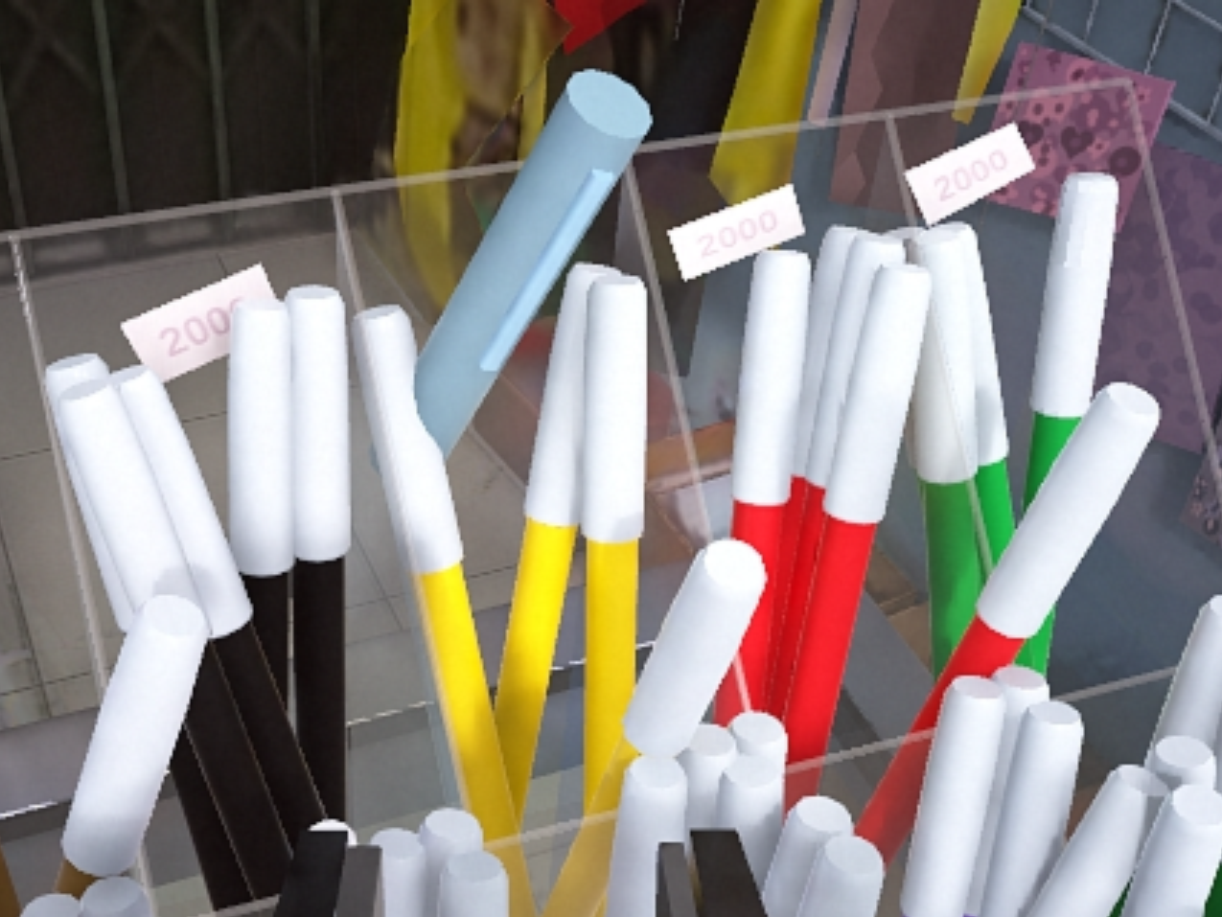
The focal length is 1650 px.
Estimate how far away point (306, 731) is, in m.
0.260
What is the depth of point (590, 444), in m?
0.249
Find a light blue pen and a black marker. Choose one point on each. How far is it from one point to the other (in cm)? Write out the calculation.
Light blue pen: pixel (527, 257), depth ≈ 21.5 cm
Black marker: pixel (237, 645), depth ≈ 24.2 cm
Gap across the image ≈ 6.7 cm
Depth gap = 24.2 − 21.5 = 2.7 cm
Straight-line distance = √(gap across the image² + depth gap²) = √(6.7² + 2.7²) = 7.2 cm
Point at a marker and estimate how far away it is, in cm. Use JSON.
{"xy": [1108, 817], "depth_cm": 22.9}
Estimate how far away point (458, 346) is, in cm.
23.1
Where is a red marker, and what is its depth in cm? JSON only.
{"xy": [1007, 613], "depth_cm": 23.7}
